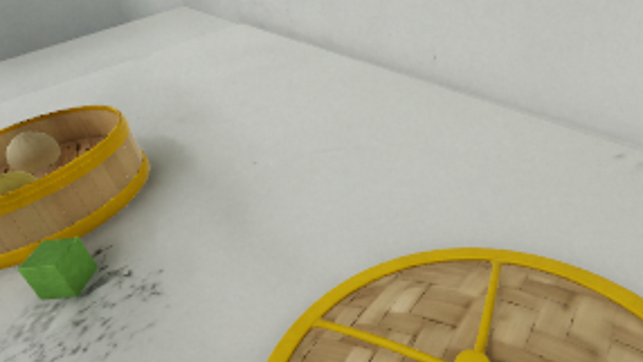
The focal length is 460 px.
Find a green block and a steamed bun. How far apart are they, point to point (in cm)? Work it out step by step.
Green block: at (52, 261), depth ≈ 34.0 cm
Steamed bun: at (28, 160), depth ≈ 49.9 cm
Offset across the image ≈ 14.9 cm
Depth offset = 49.9 − 34.0 = 15.9 cm
Straight-line distance = √(offset across the image² + depth offset²) = √(14.9² + 15.9²) = 21.8 cm
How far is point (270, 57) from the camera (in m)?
0.80
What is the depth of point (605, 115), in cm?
37.8
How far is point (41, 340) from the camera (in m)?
0.32
